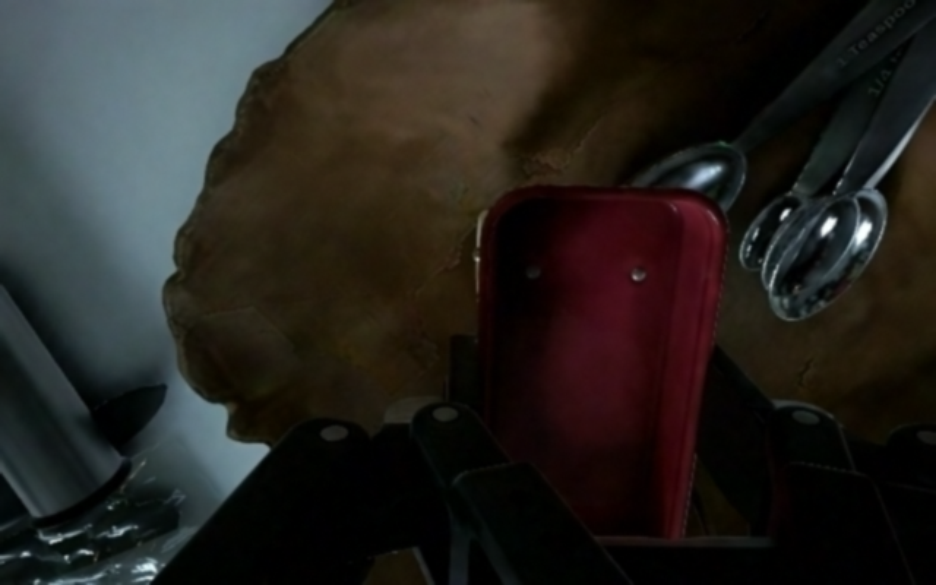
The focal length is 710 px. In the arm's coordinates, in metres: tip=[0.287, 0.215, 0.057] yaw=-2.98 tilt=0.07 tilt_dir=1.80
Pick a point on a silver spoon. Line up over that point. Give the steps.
Silver spoon: at (897, 91)
Going straight down, the gripper lands at: (553, 299)
Offset right in the picture ≈ 0.072 m
Offset up in the picture ≈ 0.064 m
Picture right, in the arm's axes = (cos(yaw), sin(yaw)) = (cos(-2.98), sin(-2.98)) = (-0.987, -0.161)
Picture up, in the arm's axes = (-sin(yaw), cos(yaw)) = (0.161, -0.987)
Move = offset right · picture right + offset up · picture up = 0.072 · (-0.987, -0.161) + 0.064 · (0.161, -0.987) = (-0.061, -0.075) m
Goal = tip + move = (0.287, 0.215) + (-0.061, -0.075) = (0.226, 0.140) m
Distance to move = √((-0.061)² + (-0.075)²) = 0.097 m
Lined up before moving (within 0.02 m)? 0.097 ≥ 0.02, so no
